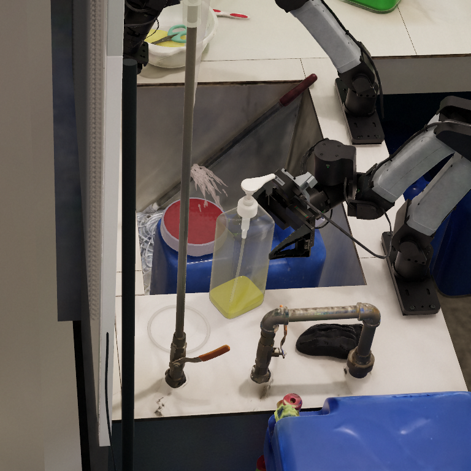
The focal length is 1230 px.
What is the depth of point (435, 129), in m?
2.02
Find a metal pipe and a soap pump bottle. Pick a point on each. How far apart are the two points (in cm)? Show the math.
Metal pipe: at (172, 378), depth ≈ 208.7 cm
Soap pump bottle: at (241, 276), depth ≈ 212.7 cm
Gap in the image plane ≈ 21.0 cm
Depth gap = 212.7 - 208.7 = 4.0 cm
Straight-line distance = √(gap in the image plane² + depth gap²) = √(21.0² + 4.0²) = 21.4 cm
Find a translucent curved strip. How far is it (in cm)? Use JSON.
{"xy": [172, 306], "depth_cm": 220.9}
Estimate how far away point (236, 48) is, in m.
2.74
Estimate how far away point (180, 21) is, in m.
2.76
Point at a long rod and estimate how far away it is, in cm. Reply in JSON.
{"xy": [287, 96], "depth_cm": 267.6}
